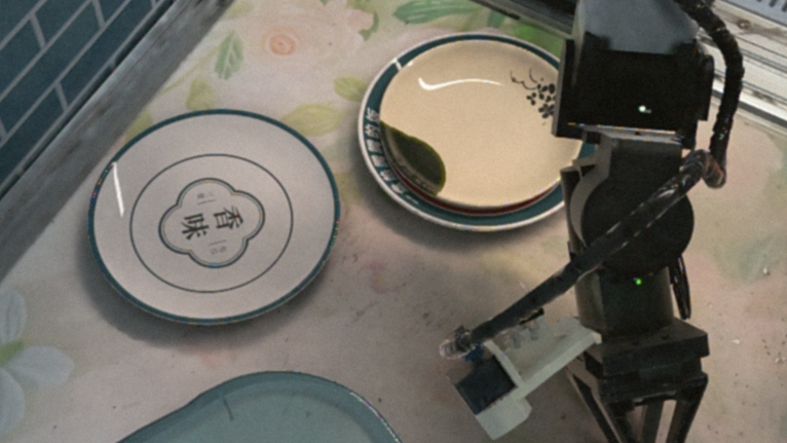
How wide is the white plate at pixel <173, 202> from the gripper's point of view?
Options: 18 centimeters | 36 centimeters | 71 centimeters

18 centimeters

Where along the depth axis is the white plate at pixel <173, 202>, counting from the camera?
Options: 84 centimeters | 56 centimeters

84 centimeters

